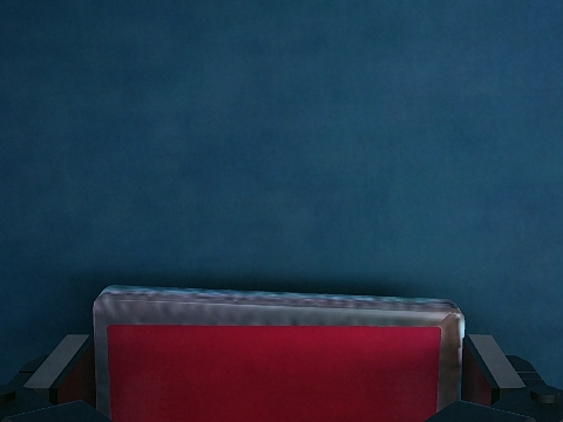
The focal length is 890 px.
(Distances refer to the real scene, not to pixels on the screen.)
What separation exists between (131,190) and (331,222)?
51 mm

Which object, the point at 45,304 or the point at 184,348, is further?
the point at 45,304

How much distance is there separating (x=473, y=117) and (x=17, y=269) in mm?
121

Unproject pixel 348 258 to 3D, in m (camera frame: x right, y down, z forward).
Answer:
(0.017, 0.012, 0.225)

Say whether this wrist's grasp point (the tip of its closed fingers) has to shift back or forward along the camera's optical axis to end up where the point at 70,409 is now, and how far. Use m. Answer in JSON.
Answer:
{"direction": "back", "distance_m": 0.067}

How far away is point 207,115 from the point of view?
21.9 centimetres

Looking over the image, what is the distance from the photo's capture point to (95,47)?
21.7 cm

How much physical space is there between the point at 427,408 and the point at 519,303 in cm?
4.6

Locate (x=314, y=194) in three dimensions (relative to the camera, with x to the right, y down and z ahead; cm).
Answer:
(0.8, -0.4, 22.2)

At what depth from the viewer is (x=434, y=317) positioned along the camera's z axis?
191 millimetres

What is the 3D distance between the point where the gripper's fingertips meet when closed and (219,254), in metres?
0.04

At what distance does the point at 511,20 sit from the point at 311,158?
59mm

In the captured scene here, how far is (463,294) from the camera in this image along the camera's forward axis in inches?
8.89

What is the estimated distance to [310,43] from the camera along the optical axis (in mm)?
216

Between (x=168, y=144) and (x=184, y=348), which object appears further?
(x=168, y=144)

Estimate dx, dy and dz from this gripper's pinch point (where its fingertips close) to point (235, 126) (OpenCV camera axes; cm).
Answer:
(-1.1, -5.8, 1.5)

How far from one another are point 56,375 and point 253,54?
0.09 meters

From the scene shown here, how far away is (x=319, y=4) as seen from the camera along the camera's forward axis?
215mm

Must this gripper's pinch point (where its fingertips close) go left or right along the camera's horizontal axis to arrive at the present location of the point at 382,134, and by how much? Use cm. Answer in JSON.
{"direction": "right", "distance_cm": 2.6}

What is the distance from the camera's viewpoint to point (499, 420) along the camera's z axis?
0.432ft

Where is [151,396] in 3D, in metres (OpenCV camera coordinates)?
(-0.029, 0.041, 0.196)

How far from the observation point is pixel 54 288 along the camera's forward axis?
226mm

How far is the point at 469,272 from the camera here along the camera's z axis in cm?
22.5
